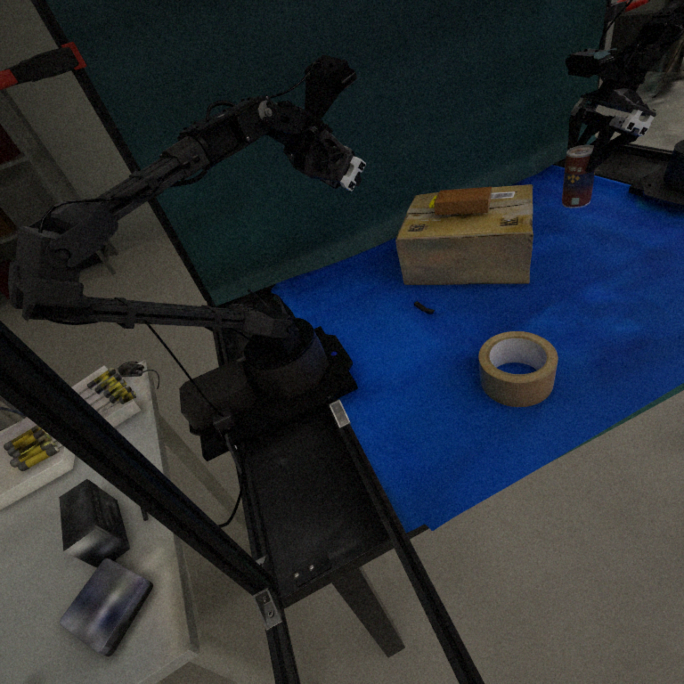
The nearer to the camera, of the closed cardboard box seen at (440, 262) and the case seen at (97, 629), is the case.
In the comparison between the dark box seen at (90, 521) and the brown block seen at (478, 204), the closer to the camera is the dark box.
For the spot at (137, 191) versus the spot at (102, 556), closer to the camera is the spot at (137, 191).
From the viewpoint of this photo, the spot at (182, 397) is 67 cm away.
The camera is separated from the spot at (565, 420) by 55 cm.
